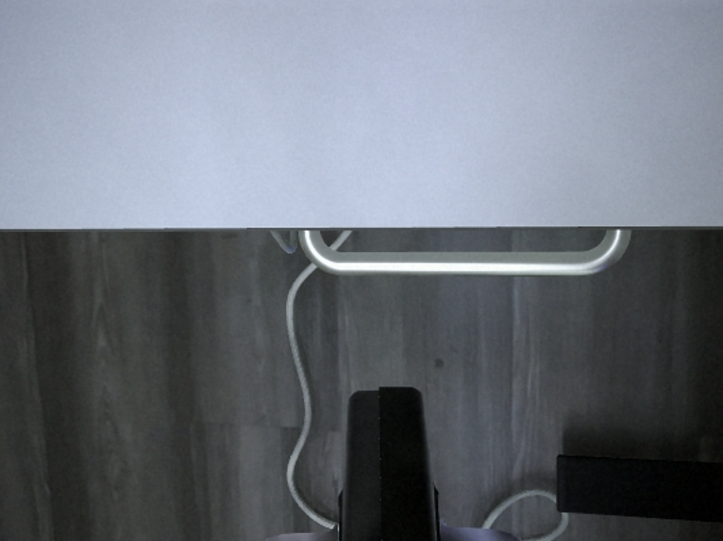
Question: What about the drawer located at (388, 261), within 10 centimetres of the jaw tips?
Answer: no

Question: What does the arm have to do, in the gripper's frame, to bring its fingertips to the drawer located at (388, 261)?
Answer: right: 0.4 centimetres, then down: 3.7 centimetres, then forward: 13.6 centimetres

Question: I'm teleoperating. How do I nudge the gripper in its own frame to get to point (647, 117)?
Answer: right: 3.9 centimetres, then up: 4.6 centimetres, then forward: 1.8 centimetres

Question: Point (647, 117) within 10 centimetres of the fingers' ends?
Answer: yes

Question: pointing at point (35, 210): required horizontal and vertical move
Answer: left: 6.4 centimetres, then up: 2.4 centimetres

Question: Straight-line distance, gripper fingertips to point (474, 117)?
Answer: approx. 5.2 centimetres

